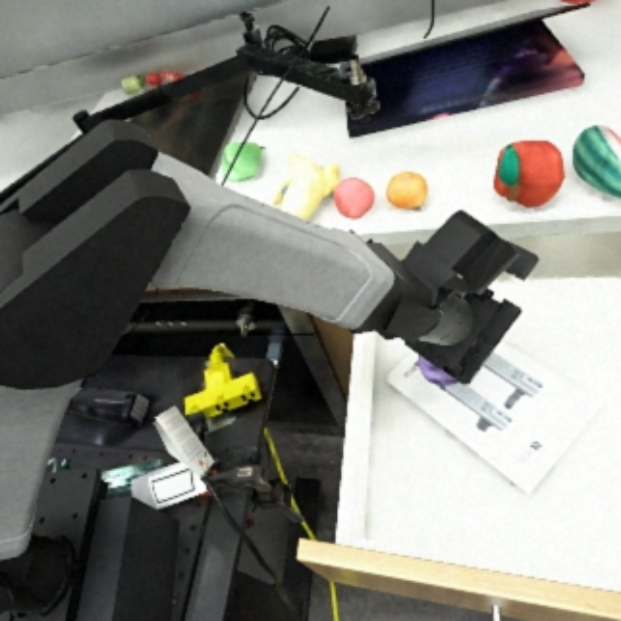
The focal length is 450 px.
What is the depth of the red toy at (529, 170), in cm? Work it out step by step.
True size ≈ 7.7 cm
Edge pixels: (529, 141), (529, 207)
Apparent size = 207 - 141 = 66 px
Depth = focal length × true size / apparent size = 450 × 7.7 / 66 = 52.5 cm
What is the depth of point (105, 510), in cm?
48.2
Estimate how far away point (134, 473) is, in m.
0.609
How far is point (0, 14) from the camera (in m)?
1.142
